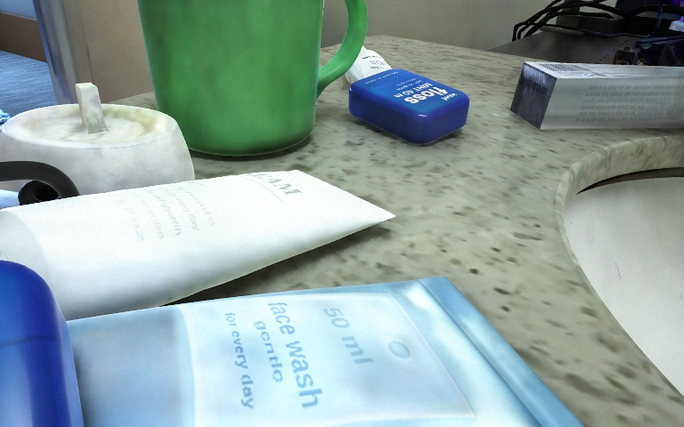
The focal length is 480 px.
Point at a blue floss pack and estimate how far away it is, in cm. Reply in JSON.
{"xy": [403, 94], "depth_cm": 23.1}
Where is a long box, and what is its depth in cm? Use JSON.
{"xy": [599, 88], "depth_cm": 24.9}
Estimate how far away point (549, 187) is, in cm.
19.4
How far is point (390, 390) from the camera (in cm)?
8.1
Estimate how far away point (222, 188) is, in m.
0.124
